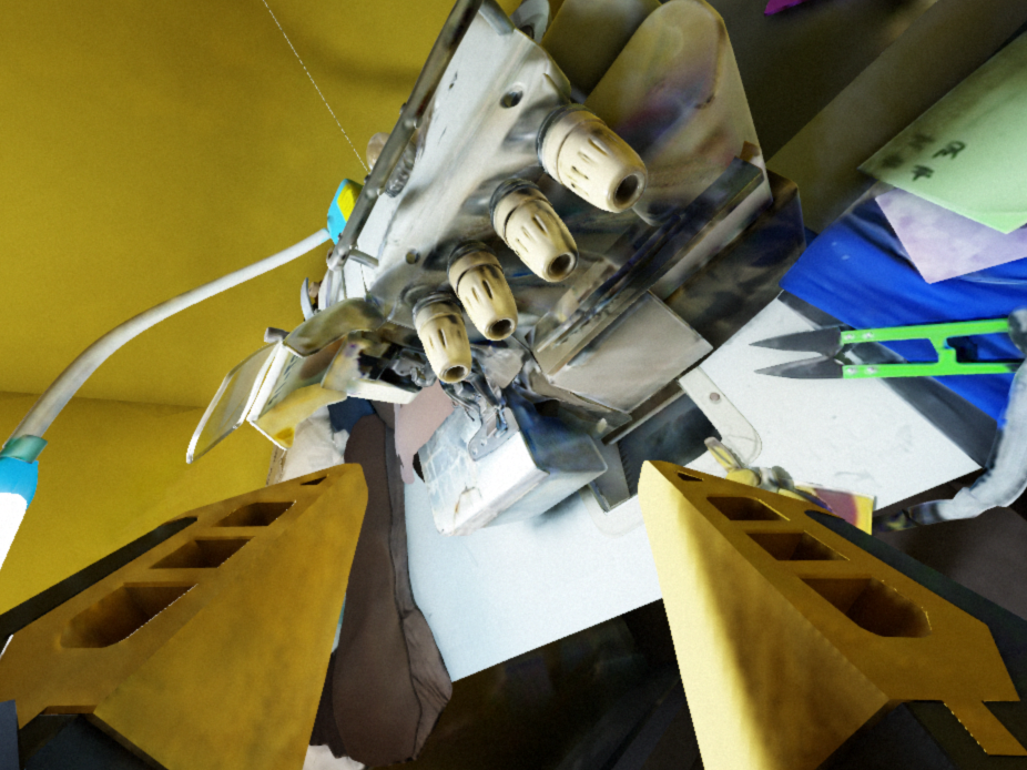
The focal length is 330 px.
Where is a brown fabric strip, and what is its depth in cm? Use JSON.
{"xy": [384, 716], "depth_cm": 32.0}
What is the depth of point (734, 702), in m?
0.055
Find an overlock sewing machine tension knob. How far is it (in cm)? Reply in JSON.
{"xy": [448, 334], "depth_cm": 13.5}
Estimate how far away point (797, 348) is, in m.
0.193
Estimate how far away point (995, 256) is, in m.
0.147
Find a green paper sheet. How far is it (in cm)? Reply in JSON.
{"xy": [1024, 107], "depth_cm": 14.6}
